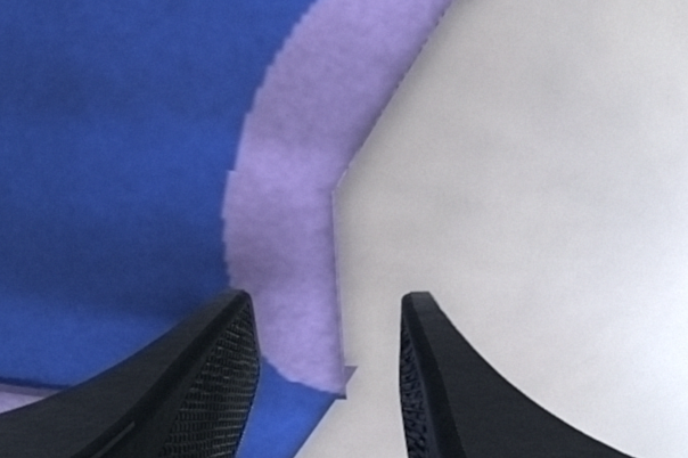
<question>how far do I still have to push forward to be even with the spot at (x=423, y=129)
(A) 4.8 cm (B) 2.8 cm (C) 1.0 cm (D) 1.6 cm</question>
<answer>(B) 2.8 cm</answer>
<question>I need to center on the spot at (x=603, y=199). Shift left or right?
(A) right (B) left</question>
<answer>(A) right</answer>
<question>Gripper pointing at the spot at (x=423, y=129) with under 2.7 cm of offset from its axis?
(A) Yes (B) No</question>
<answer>(B) No</answer>
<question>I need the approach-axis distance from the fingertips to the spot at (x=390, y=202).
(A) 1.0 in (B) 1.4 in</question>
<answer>(A) 1.0 in</answer>
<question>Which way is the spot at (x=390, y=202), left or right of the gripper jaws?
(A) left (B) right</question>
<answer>(B) right</answer>
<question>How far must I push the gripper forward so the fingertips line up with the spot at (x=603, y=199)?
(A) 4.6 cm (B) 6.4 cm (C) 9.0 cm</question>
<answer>(A) 4.6 cm</answer>
